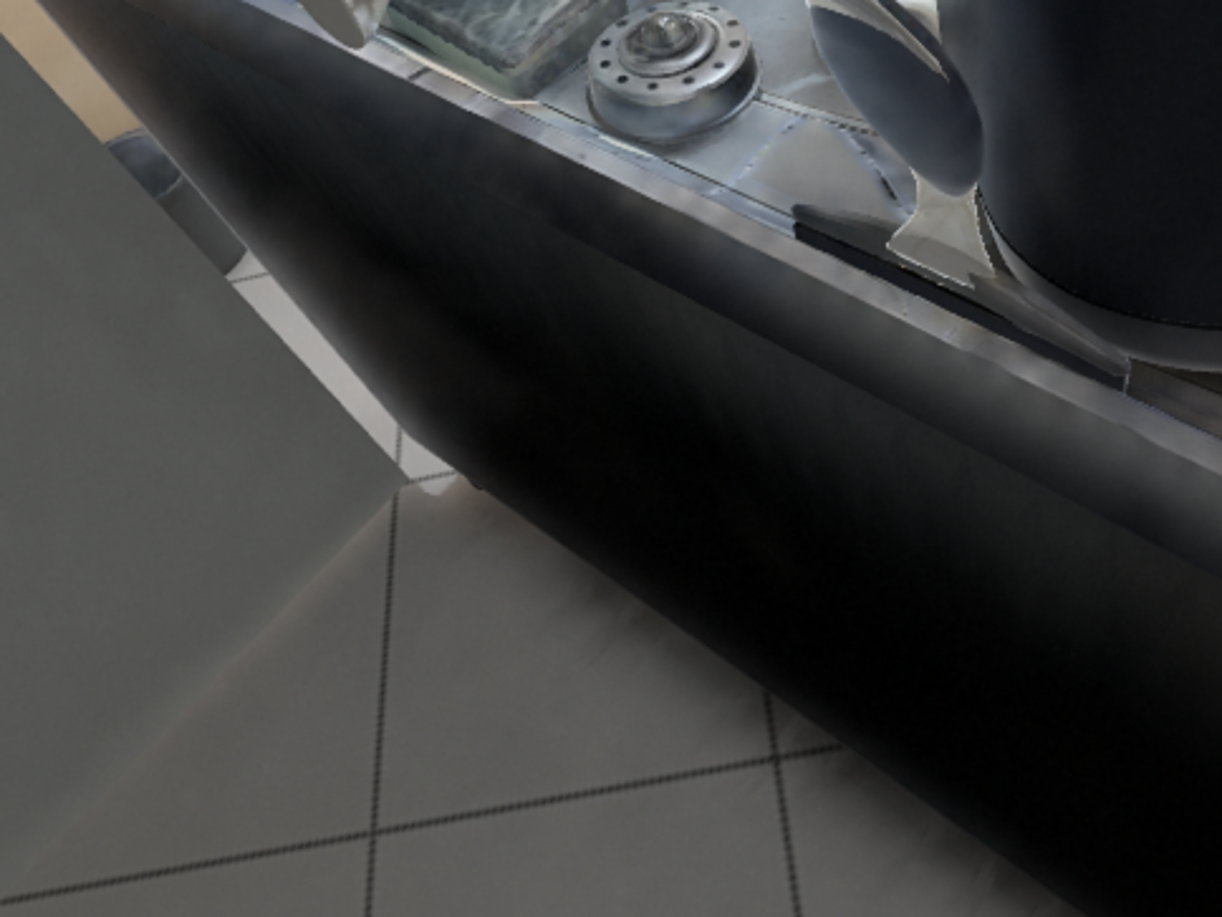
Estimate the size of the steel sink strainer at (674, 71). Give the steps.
True size ≈ 7.8 cm
Opposite edges: (588, 71), (762, 71)
Size in the image = 762 - 588 = 174 px
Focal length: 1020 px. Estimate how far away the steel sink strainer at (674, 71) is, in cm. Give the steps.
Distance = focal length * true size / size in the image = 1020 * 7.8 / 174 = 45.7 cm
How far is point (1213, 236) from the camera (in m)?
0.273
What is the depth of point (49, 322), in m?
0.925
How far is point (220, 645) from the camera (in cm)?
127.0
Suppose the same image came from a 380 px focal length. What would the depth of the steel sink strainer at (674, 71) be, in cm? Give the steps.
Distance = focal length * true size / size in the image = 380 * 7.8 / 174 = 17.0 cm
